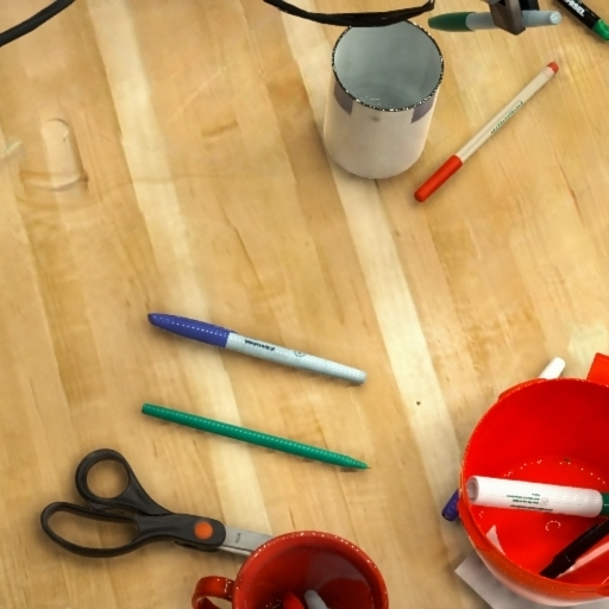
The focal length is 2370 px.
**Question:** Tell me the distance from the viewpoint to the cup seen at (377, 110). (in metres) Reply in plain English.
**Answer:** That's 1.51 m.

**Question:** Is the thick white marker seen at (570, 504) in excess of 0.8 m from the lens?
**Answer:** Yes

**Question:** Tell me the distance from the viewpoint to the black pen seen at (586, 540). (in metres) Reply in plain English.
**Answer:** Around 1.44 m.

**Question:** The thin green pen seen at (183, 419) is how far from the camera (metres)? Reply in plain English.
**Answer:** 1.50 m.

